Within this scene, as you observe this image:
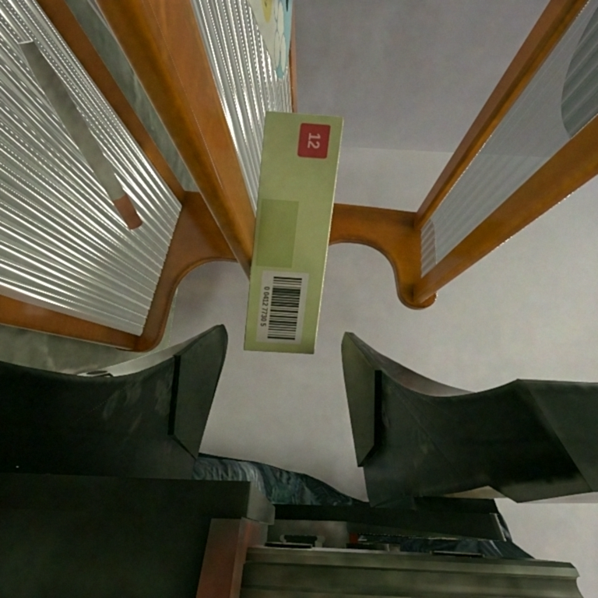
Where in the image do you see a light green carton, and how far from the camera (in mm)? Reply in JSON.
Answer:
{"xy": [301, 250], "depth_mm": 121}

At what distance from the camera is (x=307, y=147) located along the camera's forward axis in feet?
0.380

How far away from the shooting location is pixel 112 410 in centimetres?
6.2

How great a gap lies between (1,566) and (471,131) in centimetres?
26.3

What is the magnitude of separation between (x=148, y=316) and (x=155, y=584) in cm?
27.4

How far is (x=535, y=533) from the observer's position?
331mm

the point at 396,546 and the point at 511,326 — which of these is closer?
the point at 396,546

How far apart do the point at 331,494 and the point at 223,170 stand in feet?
1.023

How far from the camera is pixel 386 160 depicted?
39.3 centimetres

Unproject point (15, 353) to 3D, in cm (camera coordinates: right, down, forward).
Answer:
(-18.7, 3.6, 17.3)

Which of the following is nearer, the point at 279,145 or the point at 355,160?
the point at 279,145

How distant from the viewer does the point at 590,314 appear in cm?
36.2

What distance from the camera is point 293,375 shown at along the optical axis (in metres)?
0.369

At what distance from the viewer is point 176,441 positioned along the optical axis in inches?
3.70

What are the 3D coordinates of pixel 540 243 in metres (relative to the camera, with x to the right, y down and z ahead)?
(0.342, -0.079, 0.373)

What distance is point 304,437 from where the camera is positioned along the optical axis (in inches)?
14.10

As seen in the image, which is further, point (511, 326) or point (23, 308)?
point (511, 326)

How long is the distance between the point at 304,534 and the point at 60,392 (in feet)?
0.197
